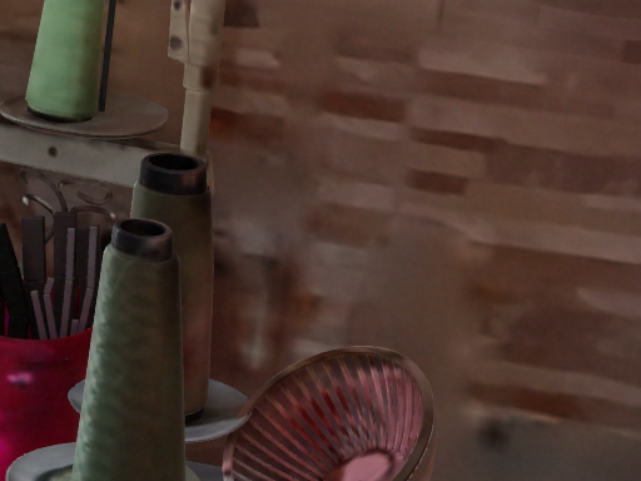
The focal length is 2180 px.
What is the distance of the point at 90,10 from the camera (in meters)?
1.473

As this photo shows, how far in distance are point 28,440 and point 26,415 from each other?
2.0 centimetres

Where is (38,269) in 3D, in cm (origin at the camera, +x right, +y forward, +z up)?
(-19.6, 151.4, -2.0)

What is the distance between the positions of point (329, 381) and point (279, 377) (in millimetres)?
38

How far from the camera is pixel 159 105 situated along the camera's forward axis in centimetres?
154.8

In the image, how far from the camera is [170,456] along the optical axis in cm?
129.8

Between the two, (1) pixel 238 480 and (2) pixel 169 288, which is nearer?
(2) pixel 169 288

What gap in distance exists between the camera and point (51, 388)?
1479 millimetres

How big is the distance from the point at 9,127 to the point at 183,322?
0.669 ft

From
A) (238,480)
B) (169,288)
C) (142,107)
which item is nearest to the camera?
(169,288)

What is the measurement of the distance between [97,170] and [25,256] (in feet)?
0.258

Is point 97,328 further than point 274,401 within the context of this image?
No

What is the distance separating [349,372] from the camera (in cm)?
147.4

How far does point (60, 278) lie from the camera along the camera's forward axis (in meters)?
1.513

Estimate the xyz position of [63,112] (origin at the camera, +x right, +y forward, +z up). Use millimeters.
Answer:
(-176, 1484, 88)

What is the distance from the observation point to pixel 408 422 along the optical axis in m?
1.458

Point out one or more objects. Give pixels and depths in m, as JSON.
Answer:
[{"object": "grey tools", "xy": [75, 323], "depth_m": 1.496}, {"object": "large olive thread cone", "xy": [140, 366], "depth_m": 1.278}, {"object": "light green thread cone", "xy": [73, 46], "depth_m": 1.475}]

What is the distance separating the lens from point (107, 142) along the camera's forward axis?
149.5 cm
